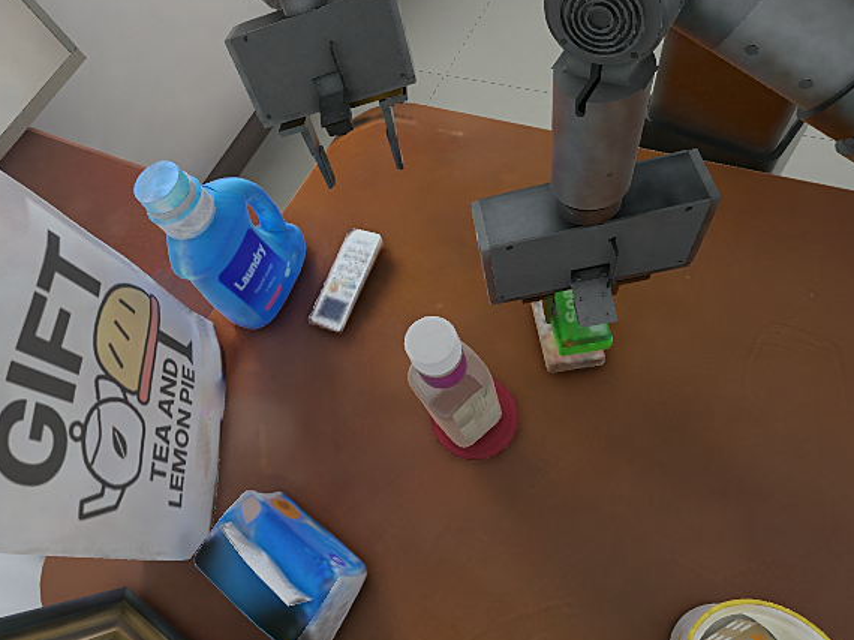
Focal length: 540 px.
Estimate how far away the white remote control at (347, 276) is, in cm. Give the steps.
Actual size ≈ 13.2 cm
Opposite edges: (324, 327), (368, 232)
Size in the image = √((368 − 324)² + (327 − 232)²) = 105 px
Distance from the camera = focal length × actual size ÷ size in the image = 540 × 13.2 ÷ 105 = 67.9 cm
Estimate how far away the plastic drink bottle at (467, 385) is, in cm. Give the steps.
Actual size ≈ 6.1 cm
Opposite edges: (429, 413), (488, 371)
Size in the image = √((488 − 429)² + (413 − 371)²) = 72 px
Distance from the camera = focal length × actual size ÷ size in the image = 540 × 6.1 ÷ 72 = 45.8 cm
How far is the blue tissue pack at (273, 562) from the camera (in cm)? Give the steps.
Actual size ≈ 14.7 cm
Opposite edges: (220, 518), (343, 620)
Size in the image = √((343 − 220)² + (620 − 518)²) = 160 px
Distance from the camera = focal length × actual size ÷ size in the image = 540 × 14.7 ÷ 160 = 49.6 cm
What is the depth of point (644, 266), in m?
0.406
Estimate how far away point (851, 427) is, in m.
0.473
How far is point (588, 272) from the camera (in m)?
0.403
